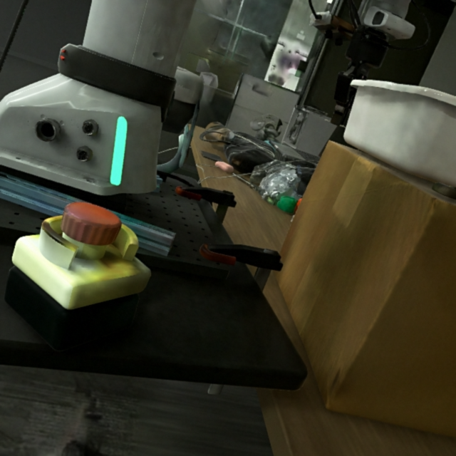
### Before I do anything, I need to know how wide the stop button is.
~0.10 meters

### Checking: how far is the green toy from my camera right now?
~1.23 meters

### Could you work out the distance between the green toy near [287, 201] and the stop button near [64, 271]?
~0.98 meters

